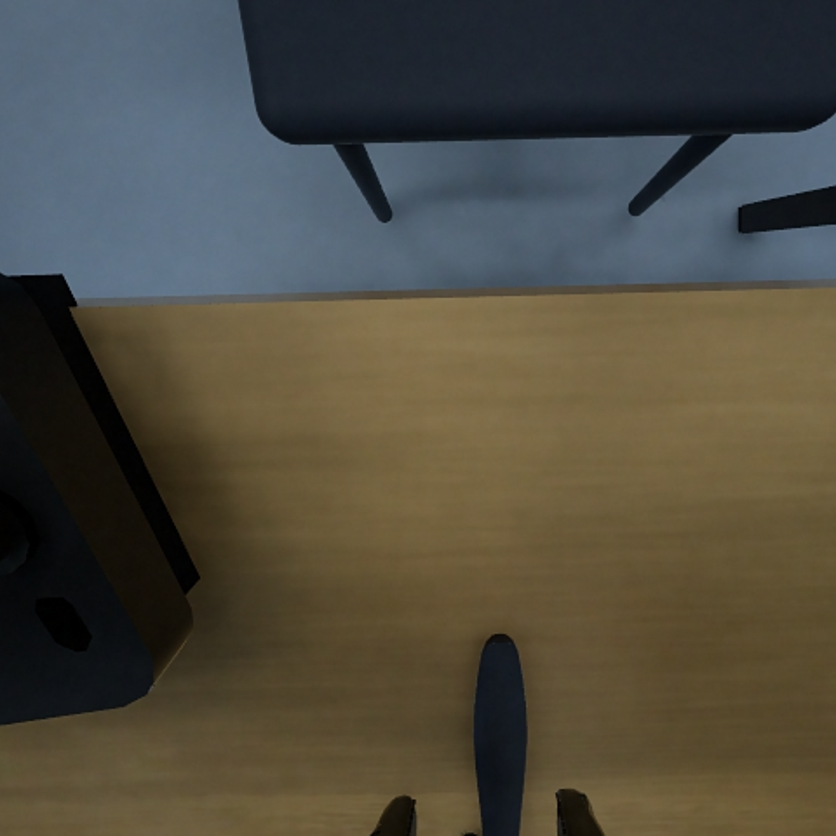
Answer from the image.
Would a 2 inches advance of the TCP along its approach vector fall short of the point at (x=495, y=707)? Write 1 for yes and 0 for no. 0
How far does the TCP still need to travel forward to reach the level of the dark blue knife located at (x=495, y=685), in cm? 2.4
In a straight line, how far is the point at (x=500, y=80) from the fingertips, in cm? 37.2
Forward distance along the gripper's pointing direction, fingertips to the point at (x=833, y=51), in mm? 281
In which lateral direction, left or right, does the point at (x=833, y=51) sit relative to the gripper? right
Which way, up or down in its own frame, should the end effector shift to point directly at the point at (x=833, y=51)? up
